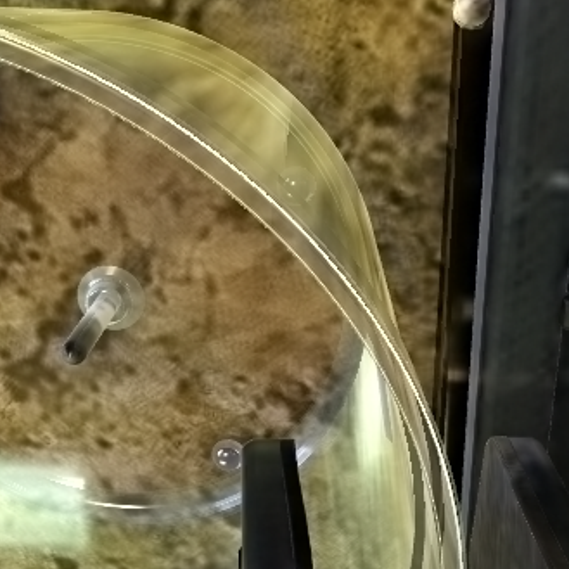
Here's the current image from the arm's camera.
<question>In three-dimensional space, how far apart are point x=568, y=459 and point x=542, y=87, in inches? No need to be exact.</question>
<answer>~3 inches</answer>
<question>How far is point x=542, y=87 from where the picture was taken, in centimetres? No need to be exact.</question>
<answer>Somewhere near 16 centimetres.</answer>
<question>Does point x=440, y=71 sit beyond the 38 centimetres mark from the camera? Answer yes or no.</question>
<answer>no</answer>
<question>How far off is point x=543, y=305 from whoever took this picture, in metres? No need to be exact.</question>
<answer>Depth: 0.17 metres.</answer>
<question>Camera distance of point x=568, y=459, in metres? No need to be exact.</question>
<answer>It's 0.18 metres away.</answer>
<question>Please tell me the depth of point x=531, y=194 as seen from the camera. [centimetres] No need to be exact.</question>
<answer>16 centimetres or so.</answer>
